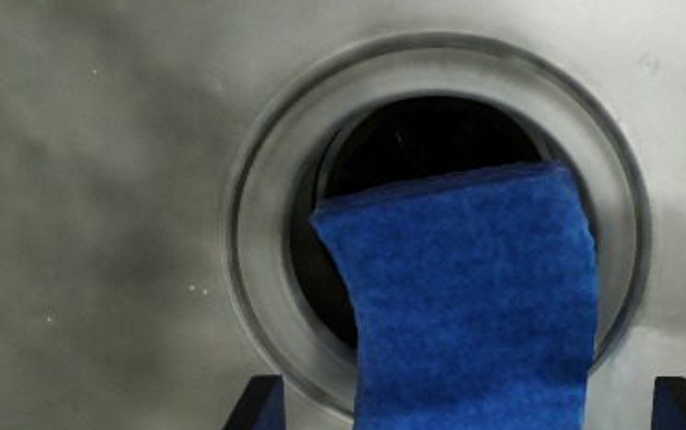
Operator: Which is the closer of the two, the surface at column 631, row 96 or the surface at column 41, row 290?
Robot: surface at column 631, row 96
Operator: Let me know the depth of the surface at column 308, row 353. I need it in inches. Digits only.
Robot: 7.9
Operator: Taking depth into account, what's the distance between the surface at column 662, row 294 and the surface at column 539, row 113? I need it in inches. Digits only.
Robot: 2.5
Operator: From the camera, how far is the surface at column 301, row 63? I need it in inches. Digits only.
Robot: 6.8
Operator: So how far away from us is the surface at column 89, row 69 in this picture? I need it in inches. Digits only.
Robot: 7.0
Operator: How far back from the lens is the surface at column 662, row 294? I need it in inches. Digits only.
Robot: 7.0
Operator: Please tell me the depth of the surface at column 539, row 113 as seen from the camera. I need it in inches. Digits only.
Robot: 6.6
